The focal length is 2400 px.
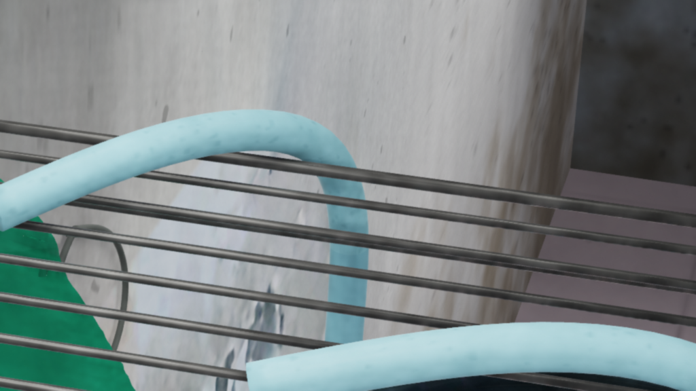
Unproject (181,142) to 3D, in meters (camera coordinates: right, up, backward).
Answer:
(-0.056, 0.018, -0.808)

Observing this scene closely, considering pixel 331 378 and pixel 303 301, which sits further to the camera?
pixel 303 301

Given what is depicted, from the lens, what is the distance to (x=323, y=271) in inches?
30.84

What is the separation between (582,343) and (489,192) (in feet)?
0.50

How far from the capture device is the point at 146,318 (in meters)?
0.75

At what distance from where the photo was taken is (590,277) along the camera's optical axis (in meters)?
0.84

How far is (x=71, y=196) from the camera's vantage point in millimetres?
792

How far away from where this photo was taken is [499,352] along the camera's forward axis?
0.69 metres

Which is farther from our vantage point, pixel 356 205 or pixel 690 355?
pixel 356 205

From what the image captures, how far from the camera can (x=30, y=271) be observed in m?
0.90

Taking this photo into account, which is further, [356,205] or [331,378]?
[356,205]

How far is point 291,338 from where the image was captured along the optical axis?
741mm

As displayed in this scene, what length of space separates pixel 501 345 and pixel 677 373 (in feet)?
0.17

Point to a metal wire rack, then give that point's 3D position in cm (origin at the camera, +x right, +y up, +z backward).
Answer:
(488, 256), at (4.6, -2.0, -79.5)

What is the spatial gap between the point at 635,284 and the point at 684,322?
76mm

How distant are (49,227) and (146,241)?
0.03 metres

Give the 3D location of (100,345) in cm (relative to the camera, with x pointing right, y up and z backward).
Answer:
(-9.6, -5.8, -92.7)

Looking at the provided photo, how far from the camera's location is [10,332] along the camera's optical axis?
0.92 m

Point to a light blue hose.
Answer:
[45,179]
